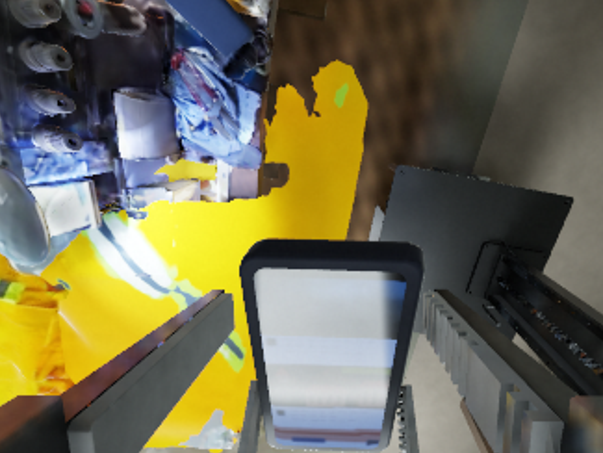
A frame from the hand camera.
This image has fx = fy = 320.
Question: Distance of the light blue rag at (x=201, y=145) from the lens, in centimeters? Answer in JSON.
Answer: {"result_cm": 47.8}

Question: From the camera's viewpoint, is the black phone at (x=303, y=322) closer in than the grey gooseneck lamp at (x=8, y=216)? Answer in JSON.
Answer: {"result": true}

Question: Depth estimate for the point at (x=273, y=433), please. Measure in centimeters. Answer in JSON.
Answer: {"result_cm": 19.5}

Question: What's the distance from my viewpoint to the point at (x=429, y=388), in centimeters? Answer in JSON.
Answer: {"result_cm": 139.9}

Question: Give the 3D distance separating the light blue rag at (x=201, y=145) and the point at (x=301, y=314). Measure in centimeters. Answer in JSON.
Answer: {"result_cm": 39.1}

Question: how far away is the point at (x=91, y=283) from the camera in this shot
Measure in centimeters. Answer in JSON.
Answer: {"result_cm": 46.4}

